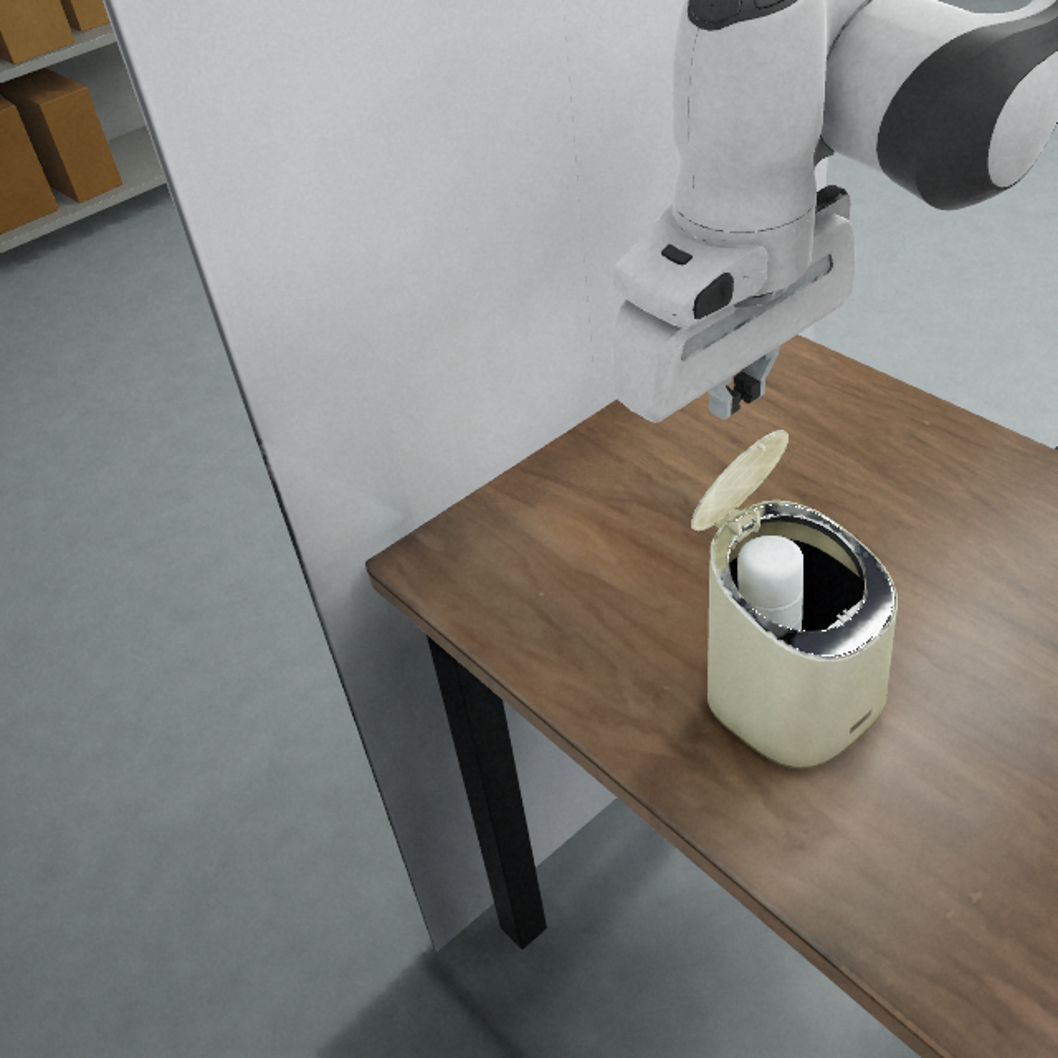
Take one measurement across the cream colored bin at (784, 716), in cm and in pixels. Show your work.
Physical size ≈ 26.8 cm
Opposite edges: (781, 429), (813, 766)
Apparent size = sqrt((813 - 781)^2 + (766 - 429)^2) = 339 px
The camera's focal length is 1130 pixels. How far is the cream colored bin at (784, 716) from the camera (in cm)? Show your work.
Depth = focal length * physical size / apparent size = 1130 * 26.8 / 339 = 89.3 cm
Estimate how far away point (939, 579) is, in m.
1.04
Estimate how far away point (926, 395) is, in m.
1.23
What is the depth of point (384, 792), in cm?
134.7
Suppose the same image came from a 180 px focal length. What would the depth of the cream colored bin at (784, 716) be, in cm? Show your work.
Depth = focal length * physical size / apparent size = 180 * 26.8 / 339 = 14.2 cm
